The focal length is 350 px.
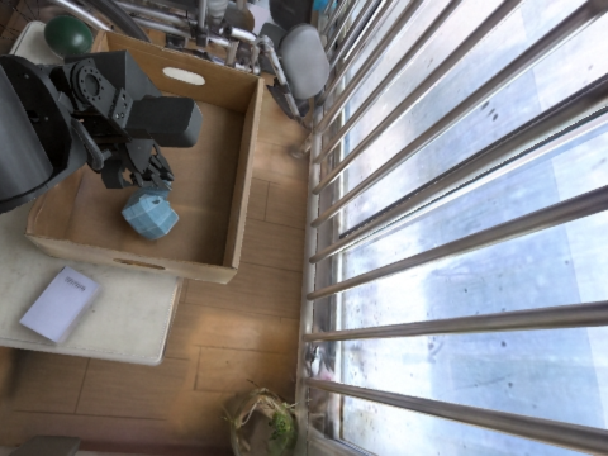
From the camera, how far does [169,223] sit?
1.765 feet

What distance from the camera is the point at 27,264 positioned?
48.4 cm

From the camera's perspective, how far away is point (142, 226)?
51.3cm

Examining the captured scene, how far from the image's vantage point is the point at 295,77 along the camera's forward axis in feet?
3.40

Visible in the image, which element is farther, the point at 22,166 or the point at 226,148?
the point at 226,148

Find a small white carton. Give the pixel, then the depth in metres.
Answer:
(67, 297), 0.464 metres

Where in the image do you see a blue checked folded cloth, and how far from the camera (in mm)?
(157, 223), 519 mm

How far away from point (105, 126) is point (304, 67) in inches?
29.53

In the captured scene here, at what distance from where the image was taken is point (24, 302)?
1.540ft

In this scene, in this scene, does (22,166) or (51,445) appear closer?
(22,166)

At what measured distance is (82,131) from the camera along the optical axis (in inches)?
12.66

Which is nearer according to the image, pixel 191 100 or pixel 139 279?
pixel 191 100

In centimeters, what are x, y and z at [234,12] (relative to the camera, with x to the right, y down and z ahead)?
(-25.1, -75.9, 122.4)

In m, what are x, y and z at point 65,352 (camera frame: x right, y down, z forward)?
(-0.343, 0.178, 0.475)

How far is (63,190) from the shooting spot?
1.576 ft

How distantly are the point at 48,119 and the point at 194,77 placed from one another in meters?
0.42

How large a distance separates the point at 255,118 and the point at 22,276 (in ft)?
1.40

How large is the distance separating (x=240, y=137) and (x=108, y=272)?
0.34 m

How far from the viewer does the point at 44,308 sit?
0.45 meters
